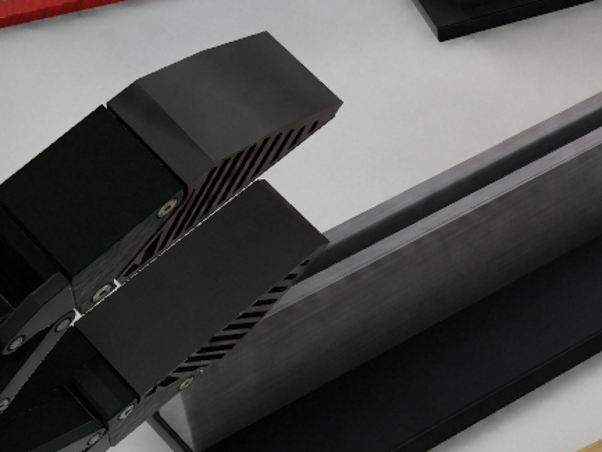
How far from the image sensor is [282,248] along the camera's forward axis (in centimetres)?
51.1

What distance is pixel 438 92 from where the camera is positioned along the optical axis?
0.792 metres

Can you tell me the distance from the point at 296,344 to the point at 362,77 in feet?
0.707

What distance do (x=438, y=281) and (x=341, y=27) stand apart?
0.753 feet

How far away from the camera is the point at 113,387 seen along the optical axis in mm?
495

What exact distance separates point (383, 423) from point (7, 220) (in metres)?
0.240

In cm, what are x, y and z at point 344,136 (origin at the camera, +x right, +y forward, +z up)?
(1.8, 77.5, 3.7)

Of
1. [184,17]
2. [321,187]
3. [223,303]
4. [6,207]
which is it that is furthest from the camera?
[184,17]

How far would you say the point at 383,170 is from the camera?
2.468 feet

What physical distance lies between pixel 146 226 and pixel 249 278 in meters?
0.103

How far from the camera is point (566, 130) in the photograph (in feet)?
2.204

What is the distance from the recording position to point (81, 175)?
407 millimetres

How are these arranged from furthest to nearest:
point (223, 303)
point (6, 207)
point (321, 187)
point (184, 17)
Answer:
1. point (184, 17)
2. point (321, 187)
3. point (223, 303)
4. point (6, 207)

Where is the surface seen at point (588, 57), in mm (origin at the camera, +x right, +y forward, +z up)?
(122, 796, 71)

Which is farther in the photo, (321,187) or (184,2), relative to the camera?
(184,2)

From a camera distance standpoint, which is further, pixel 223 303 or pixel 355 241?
pixel 355 241

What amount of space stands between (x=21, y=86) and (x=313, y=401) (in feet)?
0.910

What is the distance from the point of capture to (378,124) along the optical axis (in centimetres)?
77.9

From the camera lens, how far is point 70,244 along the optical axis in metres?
0.401

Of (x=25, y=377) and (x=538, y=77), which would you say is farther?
(x=538, y=77)

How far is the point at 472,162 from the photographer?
0.662m

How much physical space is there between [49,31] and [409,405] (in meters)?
0.337

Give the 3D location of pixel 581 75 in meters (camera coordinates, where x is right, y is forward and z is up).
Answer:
(0.117, 0.785, 0.063)
